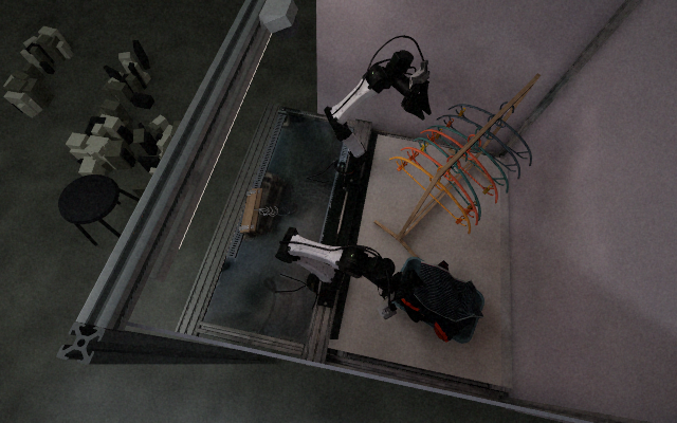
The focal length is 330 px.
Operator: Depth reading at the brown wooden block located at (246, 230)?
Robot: 1.46 metres.
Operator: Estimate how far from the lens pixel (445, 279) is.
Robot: 1.29 metres.
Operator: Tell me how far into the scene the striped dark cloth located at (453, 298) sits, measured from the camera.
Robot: 1.25 metres.
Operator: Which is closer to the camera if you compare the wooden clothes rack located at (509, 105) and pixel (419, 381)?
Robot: The wooden clothes rack located at (509, 105).
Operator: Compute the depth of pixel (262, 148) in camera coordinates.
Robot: 1.71 metres.
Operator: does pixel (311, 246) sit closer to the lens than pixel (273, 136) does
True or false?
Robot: True.
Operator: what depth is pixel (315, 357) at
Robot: 1.28 metres.
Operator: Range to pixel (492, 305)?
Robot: 1.42 metres.
